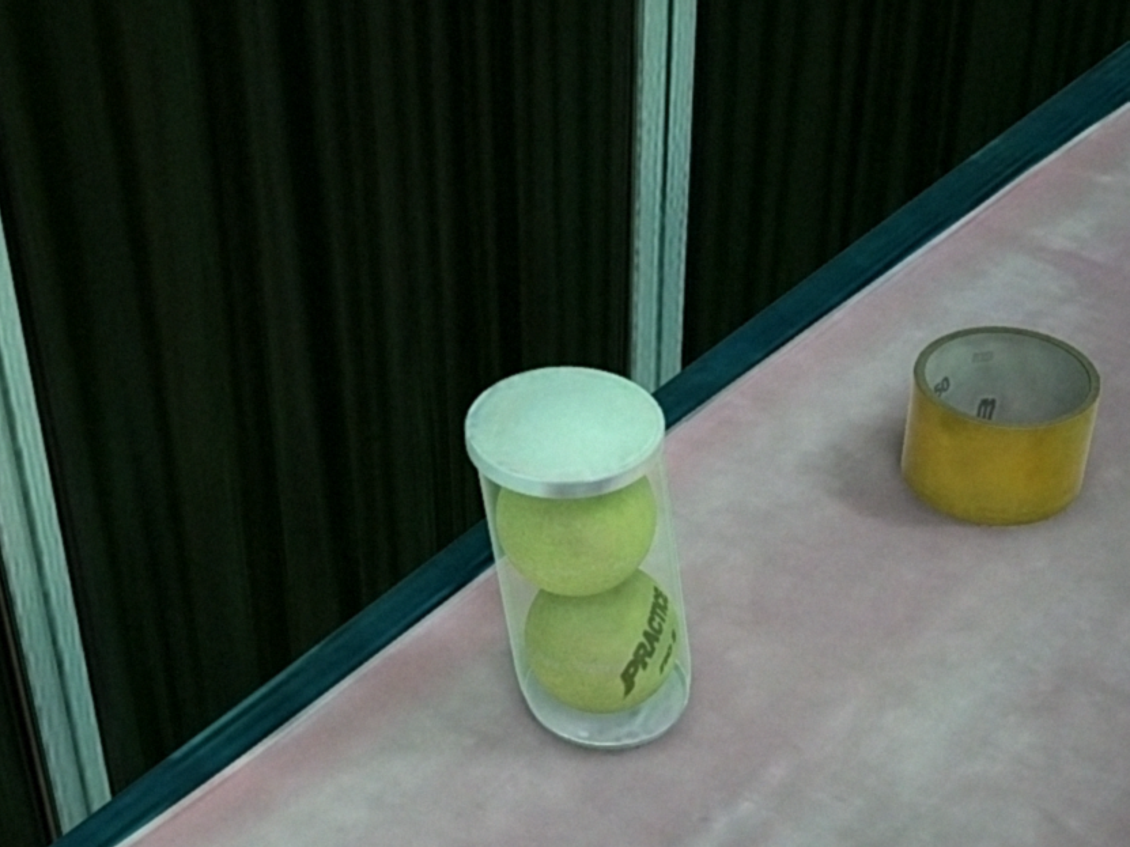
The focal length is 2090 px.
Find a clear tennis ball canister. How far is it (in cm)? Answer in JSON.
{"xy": [589, 596], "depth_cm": 82.6}
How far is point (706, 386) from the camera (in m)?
1.084
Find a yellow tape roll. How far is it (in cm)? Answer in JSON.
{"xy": [979, 385], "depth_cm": 102.7}
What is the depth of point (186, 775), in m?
0.877
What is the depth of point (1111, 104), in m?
1.306
